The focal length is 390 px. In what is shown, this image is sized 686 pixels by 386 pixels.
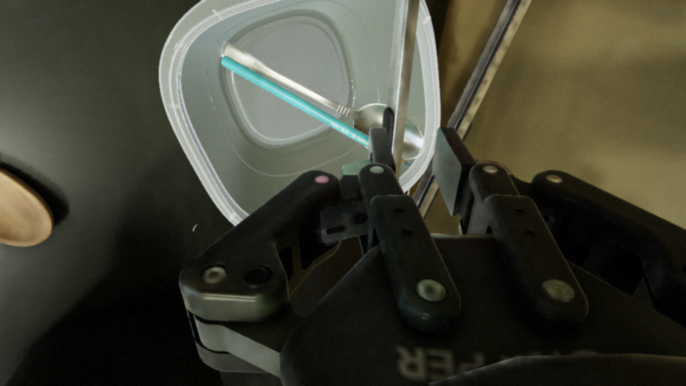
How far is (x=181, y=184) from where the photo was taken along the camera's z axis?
0.32 meters

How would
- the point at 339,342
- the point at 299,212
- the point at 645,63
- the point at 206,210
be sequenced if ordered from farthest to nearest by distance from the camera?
the point at 206,210
the point at 645,63
the point at 299,212
the point at 339,342

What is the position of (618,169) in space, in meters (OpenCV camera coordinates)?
(0.156, -0.014, 0.219)

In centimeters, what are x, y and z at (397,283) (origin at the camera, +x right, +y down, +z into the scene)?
(1.1, 1.8, 7.9)

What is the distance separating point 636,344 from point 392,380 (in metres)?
0.05

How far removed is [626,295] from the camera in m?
0.08

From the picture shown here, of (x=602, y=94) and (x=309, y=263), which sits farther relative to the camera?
(x=602, y=94)

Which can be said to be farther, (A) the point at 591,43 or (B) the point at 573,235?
(A) the point at 591,43

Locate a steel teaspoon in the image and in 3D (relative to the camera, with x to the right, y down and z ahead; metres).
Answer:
(368, 118), at (0.018, -0.054, 0.282)

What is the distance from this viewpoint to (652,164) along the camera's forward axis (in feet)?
0.67

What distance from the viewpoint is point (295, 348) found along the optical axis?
73mm

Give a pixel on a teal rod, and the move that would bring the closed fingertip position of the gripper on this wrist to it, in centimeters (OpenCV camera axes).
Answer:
(323,117), offset (-4.3, -3.3, 10.0)

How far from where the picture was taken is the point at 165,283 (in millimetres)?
353

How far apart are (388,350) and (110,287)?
343 millimetres

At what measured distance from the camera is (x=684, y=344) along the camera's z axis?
0.07 metres

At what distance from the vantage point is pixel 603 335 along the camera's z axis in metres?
0.07

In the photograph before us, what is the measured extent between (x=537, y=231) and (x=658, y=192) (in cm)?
16.1

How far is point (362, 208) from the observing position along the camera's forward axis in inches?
4.92

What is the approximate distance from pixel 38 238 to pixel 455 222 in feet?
1.11
